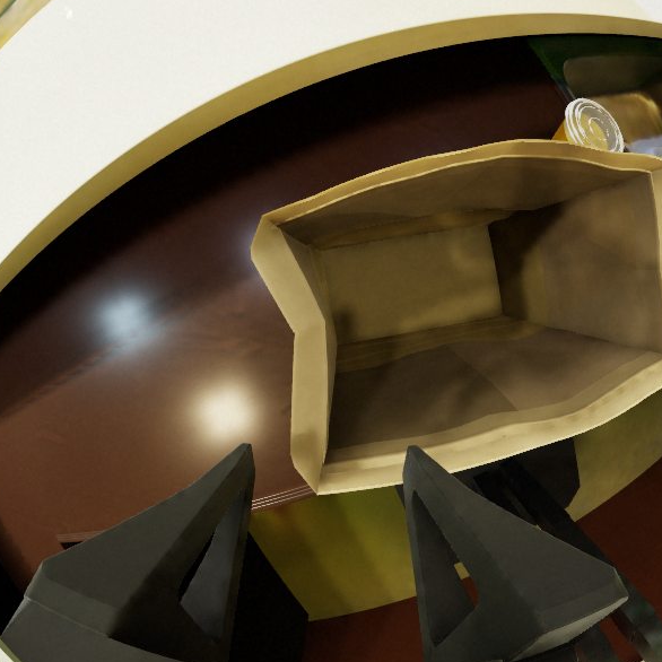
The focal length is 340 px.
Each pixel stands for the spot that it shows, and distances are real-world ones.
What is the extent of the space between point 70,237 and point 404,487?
55.1 centimetres

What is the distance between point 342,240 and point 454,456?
0.804 feet

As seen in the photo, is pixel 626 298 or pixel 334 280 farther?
pixel 334 280

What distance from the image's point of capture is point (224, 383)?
1.330ft

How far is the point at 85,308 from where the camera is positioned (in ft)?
1.35

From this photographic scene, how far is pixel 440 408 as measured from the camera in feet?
0.62

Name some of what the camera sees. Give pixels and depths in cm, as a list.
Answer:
- brown paper bag (456,282): 37.8 cm

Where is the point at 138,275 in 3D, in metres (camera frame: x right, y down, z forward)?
(-0.254, -0.073, 0.401)

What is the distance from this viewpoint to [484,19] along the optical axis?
0.14 metres

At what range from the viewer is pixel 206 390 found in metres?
0.41

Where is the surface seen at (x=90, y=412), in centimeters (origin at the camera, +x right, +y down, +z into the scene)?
(-36.4, 12.6, 42.5)

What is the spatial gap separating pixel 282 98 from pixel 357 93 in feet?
0.32

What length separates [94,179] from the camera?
0.16m

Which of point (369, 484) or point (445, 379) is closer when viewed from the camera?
point (369, 484)

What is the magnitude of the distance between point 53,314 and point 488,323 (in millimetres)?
606

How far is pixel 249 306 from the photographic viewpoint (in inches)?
15.58

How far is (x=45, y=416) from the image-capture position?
43.4 cm

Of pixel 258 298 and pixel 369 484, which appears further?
pixel 258 298
